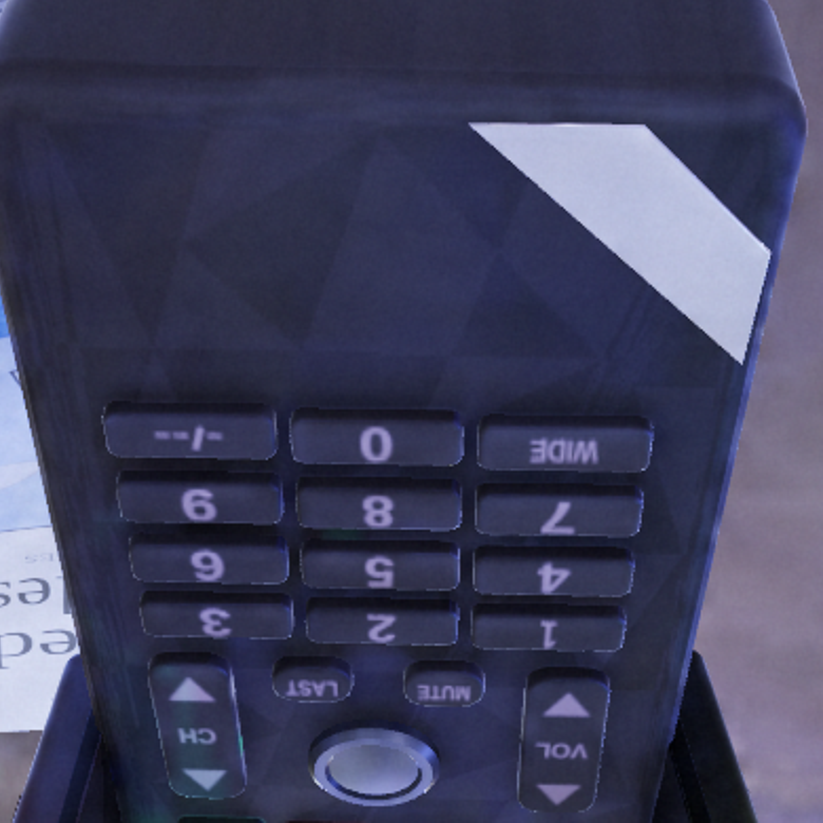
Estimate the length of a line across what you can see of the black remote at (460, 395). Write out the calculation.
Physical size ≈ 5.4 cm
Edge pixels: (23, 395), (748, 395)
Size in pixels = 748 - 23 = 725 px
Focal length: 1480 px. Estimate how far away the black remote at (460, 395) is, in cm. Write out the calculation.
Depth = focal length · physical size / size in pixels = 1480 · 5.4 / 725 = 11.0 cm
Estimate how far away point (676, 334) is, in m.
0.10
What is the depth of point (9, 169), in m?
0.10
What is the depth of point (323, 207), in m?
0.10
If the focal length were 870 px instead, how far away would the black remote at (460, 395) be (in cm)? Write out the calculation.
Depth = focal length · physical size / size in pixels = 870 · 5.4 / 725 = 6.5 cm
